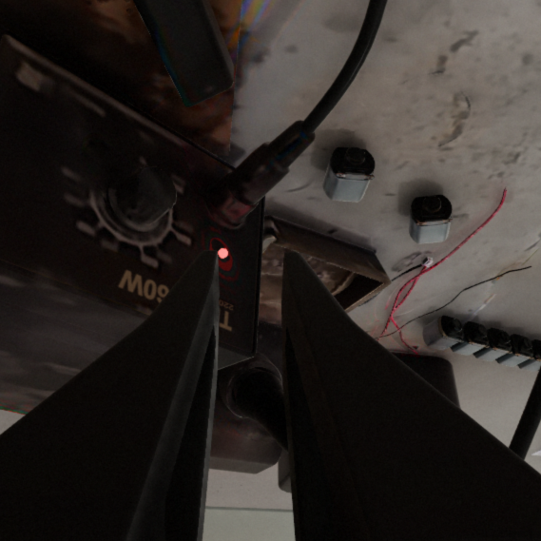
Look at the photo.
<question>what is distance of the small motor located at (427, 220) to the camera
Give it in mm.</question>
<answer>278 mm</answer>
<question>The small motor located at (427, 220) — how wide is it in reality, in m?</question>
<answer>0.020 m</answer>
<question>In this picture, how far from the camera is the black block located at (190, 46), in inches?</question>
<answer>7.7 in</answer>
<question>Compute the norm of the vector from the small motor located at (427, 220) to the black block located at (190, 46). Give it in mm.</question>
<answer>136 mm</answer>
